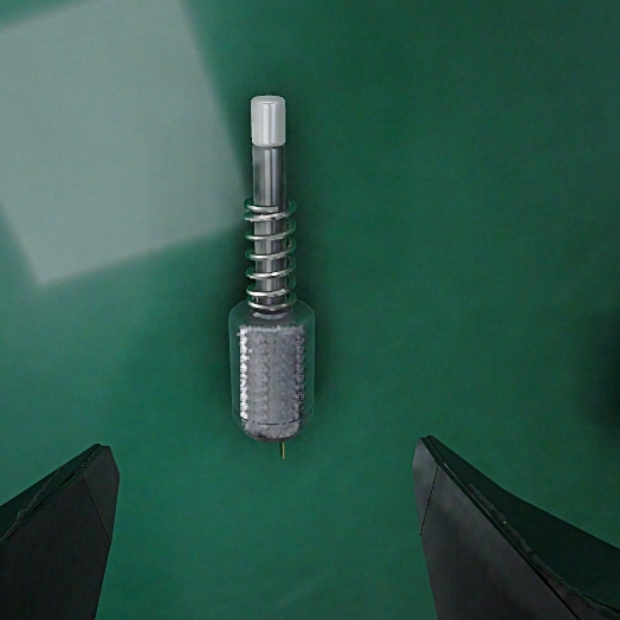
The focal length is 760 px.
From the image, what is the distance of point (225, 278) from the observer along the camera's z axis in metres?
0.193

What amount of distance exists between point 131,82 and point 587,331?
13.1 cm

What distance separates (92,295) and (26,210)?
2.6 centimetres

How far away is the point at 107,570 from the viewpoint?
23.1cm

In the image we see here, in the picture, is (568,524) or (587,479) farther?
(587,479)

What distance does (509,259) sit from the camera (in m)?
0.193

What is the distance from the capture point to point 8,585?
9.6cm

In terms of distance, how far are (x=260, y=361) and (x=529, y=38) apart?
9.5 cm

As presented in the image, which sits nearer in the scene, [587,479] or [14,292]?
[14,292]

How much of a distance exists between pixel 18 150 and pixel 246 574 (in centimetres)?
14.0

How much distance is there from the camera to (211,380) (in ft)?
0.671

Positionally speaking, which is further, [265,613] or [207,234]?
[265,613]

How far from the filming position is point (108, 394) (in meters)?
0.205

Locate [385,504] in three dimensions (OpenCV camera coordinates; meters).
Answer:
(0.022, 0.057, 0.223)

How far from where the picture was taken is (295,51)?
0.171 metres

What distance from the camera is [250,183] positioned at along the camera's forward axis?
183mm

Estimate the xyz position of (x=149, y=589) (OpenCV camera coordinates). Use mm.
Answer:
(-50, 87, 234)
